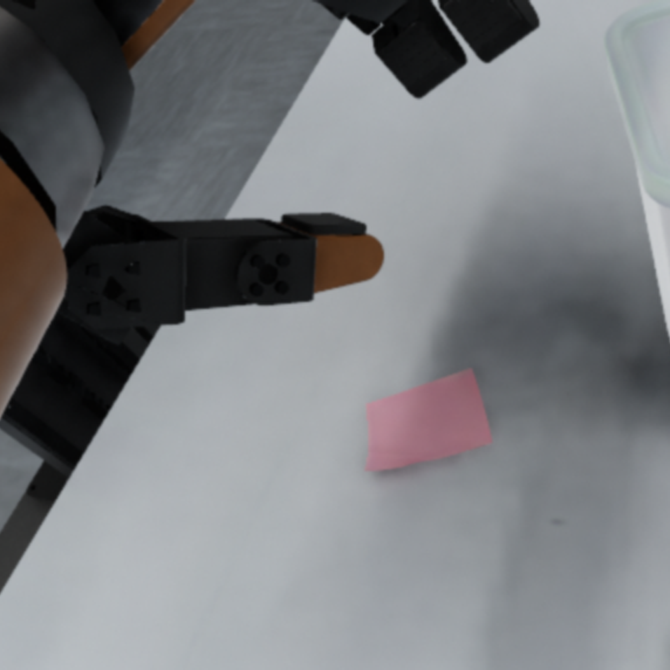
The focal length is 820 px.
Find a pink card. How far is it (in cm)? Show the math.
Position in the image: (412, 421)
Edge pixels: (368, 439), (483, 405)
Apparent size = √((483 - 368)² + (439 - 405)²) = 120 px
Physical size ≈ 6.5 cm
Distance from the camera = focal length · physical size / apparent size = 820 · 6.5 / 120 = 44.4 cm
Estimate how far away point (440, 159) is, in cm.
56.7
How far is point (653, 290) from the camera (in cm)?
45.0
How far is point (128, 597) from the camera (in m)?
0.429
